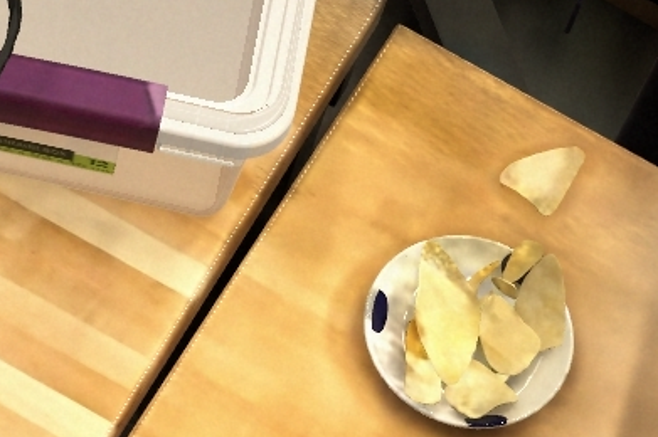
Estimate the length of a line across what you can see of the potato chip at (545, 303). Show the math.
Actual size ≈ 3.2 cm
Edges: (515, 303), (565, 303)
Size in the image = 565 − 515 = 50 px
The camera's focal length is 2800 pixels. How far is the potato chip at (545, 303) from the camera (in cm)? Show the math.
Depth = focal length × actual size / size in the image = 2800 × 3.2 / 50 = 179.2 cm
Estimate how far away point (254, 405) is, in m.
1.803
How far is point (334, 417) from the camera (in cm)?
180.5
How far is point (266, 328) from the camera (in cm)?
182.8
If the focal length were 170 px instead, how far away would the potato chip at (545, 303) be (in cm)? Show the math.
Depth = focal length × actual size / size in the image = 170 × 3.2 / 50 = 10.9 cm
